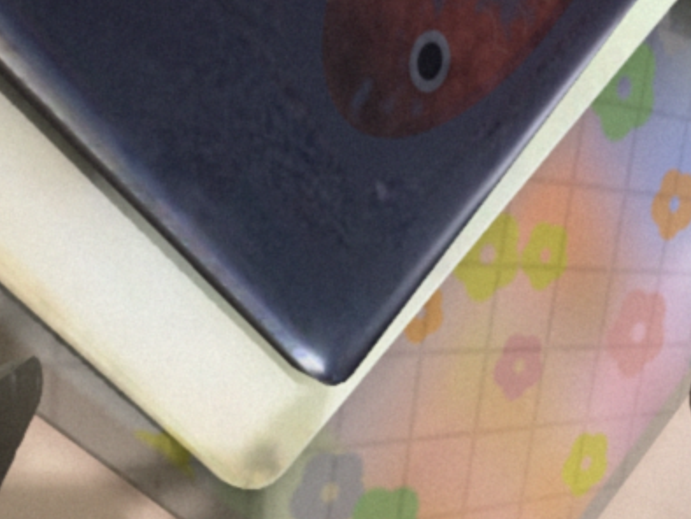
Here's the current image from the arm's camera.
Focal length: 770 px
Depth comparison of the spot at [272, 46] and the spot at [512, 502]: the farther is the spot at [512, 502].
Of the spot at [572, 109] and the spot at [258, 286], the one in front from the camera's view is the spot at [258, 286].
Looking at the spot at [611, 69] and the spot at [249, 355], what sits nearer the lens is the spot at [249, 355].
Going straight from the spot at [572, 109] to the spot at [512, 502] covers 15 centimetres.
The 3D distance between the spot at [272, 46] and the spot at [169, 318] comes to 7 centimetres.
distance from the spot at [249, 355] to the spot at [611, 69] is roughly 16 centimetres
